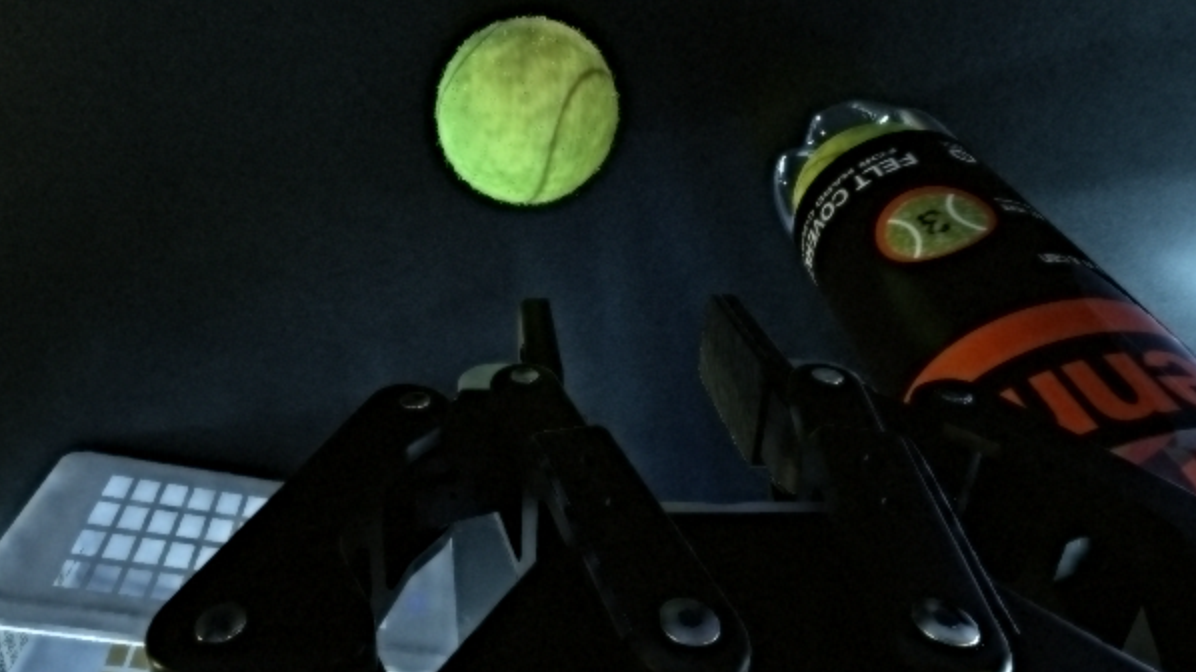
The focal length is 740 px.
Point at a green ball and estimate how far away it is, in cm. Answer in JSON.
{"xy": [551, 109], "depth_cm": 24.8}
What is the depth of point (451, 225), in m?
0.351
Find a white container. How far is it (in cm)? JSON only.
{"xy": [131, 513], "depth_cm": 49.0}
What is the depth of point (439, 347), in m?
0.399
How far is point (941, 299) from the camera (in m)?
0.213
